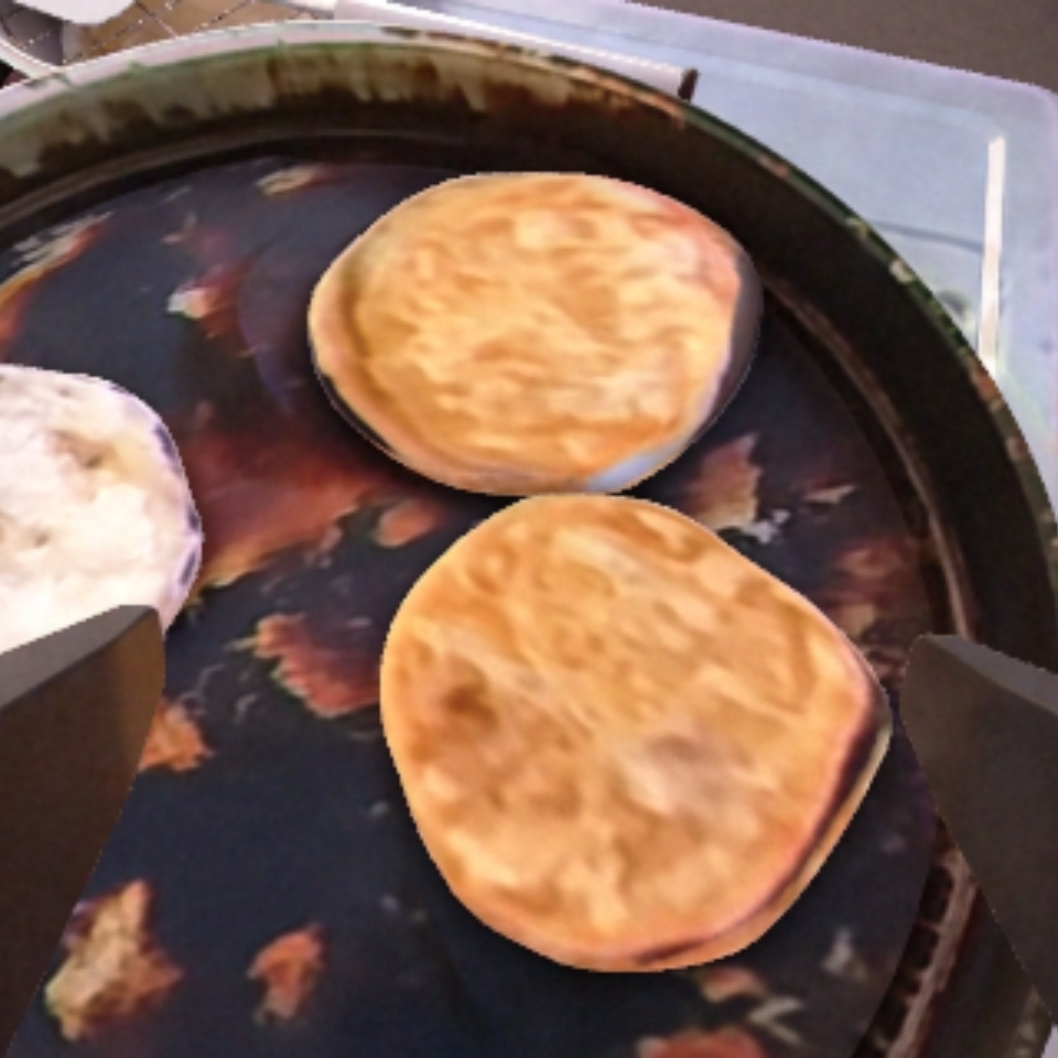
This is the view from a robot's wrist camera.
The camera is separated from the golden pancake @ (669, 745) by 34.9 centimeters.
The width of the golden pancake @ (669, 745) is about 17.7 centimeters.
